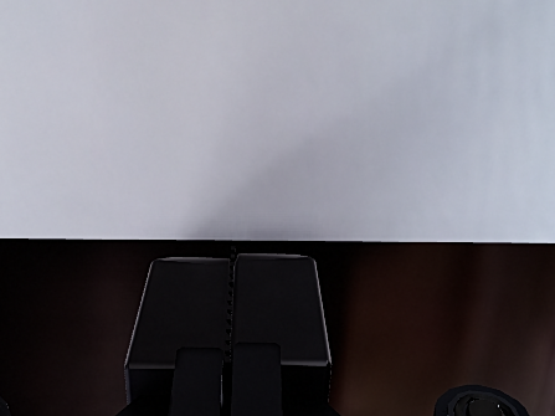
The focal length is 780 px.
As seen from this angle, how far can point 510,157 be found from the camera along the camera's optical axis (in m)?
0.08

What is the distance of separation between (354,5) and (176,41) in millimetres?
16

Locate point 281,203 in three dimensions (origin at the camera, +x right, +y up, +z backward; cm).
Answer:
(0.0, 0.1, -7.9)

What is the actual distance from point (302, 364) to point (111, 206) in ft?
0.09

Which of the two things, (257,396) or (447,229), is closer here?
(257,396)

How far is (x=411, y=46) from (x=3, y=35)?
0.122ft

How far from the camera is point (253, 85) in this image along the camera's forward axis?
7.3 cm

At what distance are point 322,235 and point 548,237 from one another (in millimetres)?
24

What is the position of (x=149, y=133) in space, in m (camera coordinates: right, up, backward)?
(-0.012, 0.007, -0.075)

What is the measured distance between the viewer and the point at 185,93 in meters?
0.07

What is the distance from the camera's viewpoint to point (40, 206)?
7.9cm

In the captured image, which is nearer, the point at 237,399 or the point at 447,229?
the point at 237,399

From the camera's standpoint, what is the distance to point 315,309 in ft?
0.23

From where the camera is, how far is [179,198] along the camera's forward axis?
79 millimetres

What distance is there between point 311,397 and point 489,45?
0.116 feet

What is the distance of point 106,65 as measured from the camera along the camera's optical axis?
7.2 centimetres

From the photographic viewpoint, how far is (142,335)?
0.07 m

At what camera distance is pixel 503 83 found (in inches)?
2.88

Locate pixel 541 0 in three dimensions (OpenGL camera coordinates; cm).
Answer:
(2.3, 1.8, -6.9)
